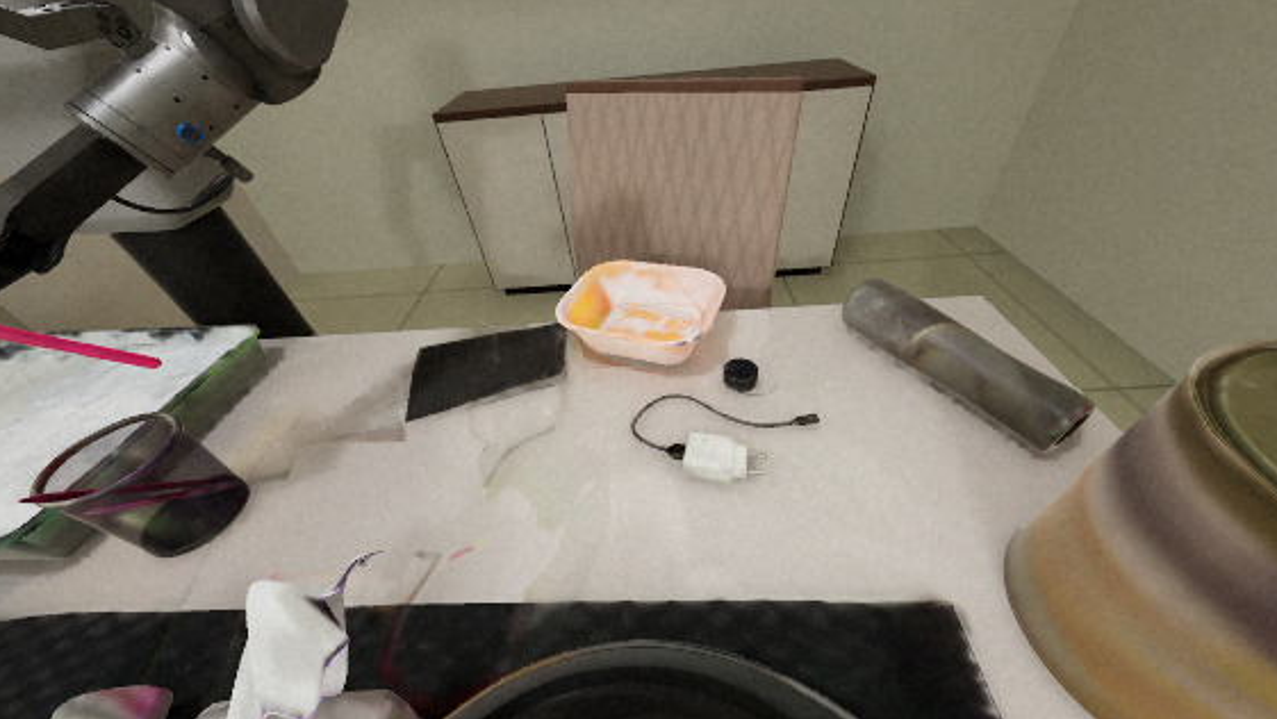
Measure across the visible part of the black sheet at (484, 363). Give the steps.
Physical size ≈ 19.5 cm
Edge pixels: (409, 386), (566, 339)
Apparent size = √((566 − 409)² + (386 − 339)²) = 164 px
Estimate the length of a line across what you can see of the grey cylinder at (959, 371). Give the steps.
Physical size ≈ 6.1 cm
Edge pixels: (948, 391), (980, 336)
Apparent size = √((980 − 948)² + (391 − 336)²) = 64 px
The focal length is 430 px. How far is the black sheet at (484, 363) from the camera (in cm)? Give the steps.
Depth = focal length × physical size / apparent size = 430 × 19.5 / 164 = 51.1 cm
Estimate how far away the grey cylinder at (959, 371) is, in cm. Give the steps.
Depth = focal length × physical size / apparent size = 430 × 6.1 / 64 = 41.0 cm
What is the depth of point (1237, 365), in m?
0.218
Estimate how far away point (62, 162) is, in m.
0.267
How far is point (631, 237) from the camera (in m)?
1.023
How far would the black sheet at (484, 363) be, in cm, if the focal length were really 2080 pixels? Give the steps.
Depth = focal length × physical size / apparent size = 2080 × 19.5 / 164 = 247.3 cm
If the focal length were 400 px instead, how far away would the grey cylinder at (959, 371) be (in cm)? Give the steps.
Depth = focal length × physical size / apparent size = 400 × 6.1 / 64 = 38.1 cm
